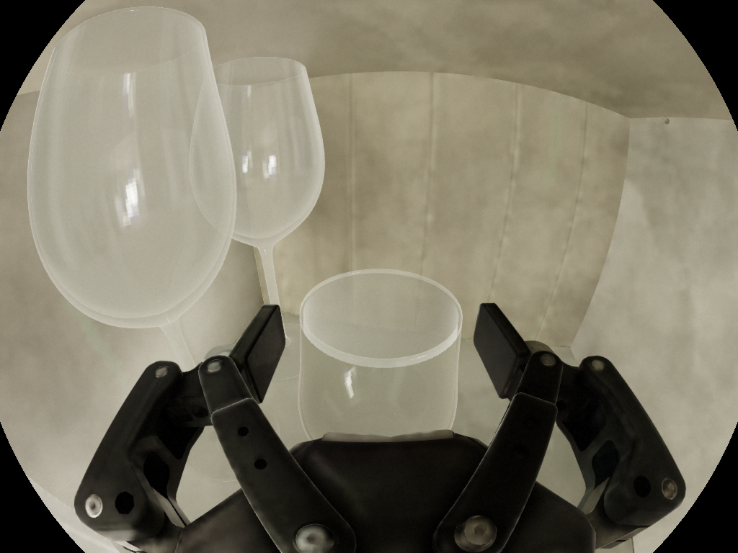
Order the point at (642, 289) and the clear wine glass located at (138, 79) by distance to the camera: which is closest? Use a full sentence. -> The point at (642, 289) and the clear wine glass located at (138, 79) differ in depth, and the closer of them is the clear wine glass located at (138, 79).
Order the point at (358, 221) and the point at (92, 329) by distance to the camera: which is closest? Use a full sentence. -> The point at (358, 221) and the point at (92, 329) differ in depth, and the closer of them is the point at (92, 329).
Order the point at (543, 194) and the point at (422, 48) by distance to the camera: which is closest? Use a full sentence. -> The point at (543, 194) and the point at (422, 48) differ in depth, and the closer of them is the point at (422, 48).
Order the point at (396, 39) and the point at (554, 291) by distance to the camera: which is closest? Use a full sentence. -> The point at (396, 39) and the point at (554, 291) differ in depth, and the closer of them is the point at (396, 39).
Calculate the distance from the point at (92, 329) to the clear wine glass located at (138, 79). (Unit: cm) Use a full sentence. -> The Euclidean distance from the point at (92, 329) to the clear wine glass located at (138, 79) measures 14.1 cm.
What is the true 3D distance from the point at (422, 48) to the point at (642, 289)? (Unit: cm) Use a full sentence. -> Taking depth into account, the point at (422, 48) and the point at (642, 289) are 22.2 cm apart.
